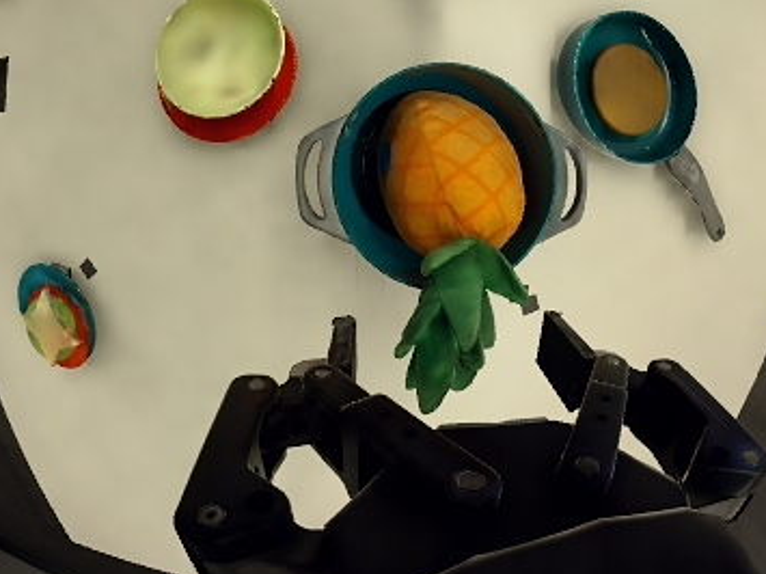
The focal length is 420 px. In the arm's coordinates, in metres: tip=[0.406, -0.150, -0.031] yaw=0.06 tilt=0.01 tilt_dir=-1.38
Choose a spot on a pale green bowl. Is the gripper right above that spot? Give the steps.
Pale green bowl: at (223, 24)
Where the gripper would land: (443, 318)
Offset right in the image ≈ -0.127 m
Offset up in the image ≈ 0.156 m
Image right, in the arm's axes = (cos(yaw), sin(yaw)) = (cos(0.06), sin(0.06)) = (0.998, 0.060)
Image up, in the arm's axes = (-sin(yaw), cos(yaw)) = (-0.060, 0.998)
Move = offset right * image right + offset up * image up = -0.127 * (0.998, 0.060) + 0.156 * (-0.060, 0.998) = (-0.136, 0.148) m
Goal = tip + move = (0.406, -0.150) + (-0.136, 0.148) = (0.270, -0.002) m
Length of the move = sqrt((-0.136)^2 + 0.148^2) = 0.201 m
Lined up (within 0.02 m)? 0.201 >= 0.02, so no
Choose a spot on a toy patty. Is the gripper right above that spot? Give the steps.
Toy patty: at (628, 85)
Where the gripper would land: (443, 318)
Offset right in the image ≈ 0.150 m
Offset up in the image ≈ 0.126 m
Image right, in the arm's axes = (cos(yaw), sin(yaw)) = (cos(0.06), sin(0.06)) = (0.998, 0.060)
Image up, in the arm's axes = (-sin(yaw), cos(yaw)) = (-0.060, 0.998)
Move = offset right * image right + offset up * image up = 0.150 * (0.998, 0.060) + 0.126 * (-0.060, 0.998) = (0.142, 0.135) m
Goal = tip + move = (0.406, -0.150) + (0.142, 0.135) = (0.548, -0.015) m
Length of the move = sqrt(0.142^2 + 0.135^2) = 0.196 m
Lined up (within 0.02 m)? 0.196 >= 0.02, so no
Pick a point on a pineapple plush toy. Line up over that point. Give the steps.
Pineapple plush toy: at (443, 193)
Where the gripper would land: (443, 318)
Offset right in the image ≈ 0.001 m
Offset up in the image ≈ 0.052 m
Image right, in the arm's axes = (cos(yaw), sin(yaw)) = (cos(0.06), sin(0.06)) = (0.998, 0.060)
Image up, in the arm's axes = (-sin(yaw), cos(yaw)) = (-0.060, 0.998)
Move = offset right * image right + offset up * image up = 0.001 * (0.998, 0.060) + 0.052 * (-0.060, 0.998) = (-0.002, 0.052) m
Goal = tip + move = (0.406, -0.150) + (-0.002, 0.052) = (0.404, -0.098) m
Length of the move = sqrt((-0.002)^2 + 0.052^2) = 0.052 m
Lined up already (within 0.02 m)? 0.052 >= 0.02, so no
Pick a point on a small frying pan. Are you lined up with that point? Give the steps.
Small frying pan: at (674, 117)
Where the gripper would land: (443, 318)
Offset right in the image ≈ 0.204 m
Offset up in the image ≈ 0.111 m
Image right, in the arm's axes = (cos(yaw), sin(yaw)) = (cos(0.06), sin(0.06)) = (0.998, 0.060)
Image up, in the arm's axes = (-sin(yaw), cos(yaw)) = (-0.060, 0.998)
Move = offset right * image right + offset up * image up = 0.204 * (0.998, 0.060) + 0.111 * (-0.060, 0.998) = (0.197, 0.123) m
Goal = tip + move = (0.406, -0.150) + (0.197, 0.123) = (0.603, -0.027) m
Length of the move = sqrt(0.197^2 + 0.123^2) = 0.232 m
Lined up (within 0.02 m)? 0.232 >= 0.02, so no
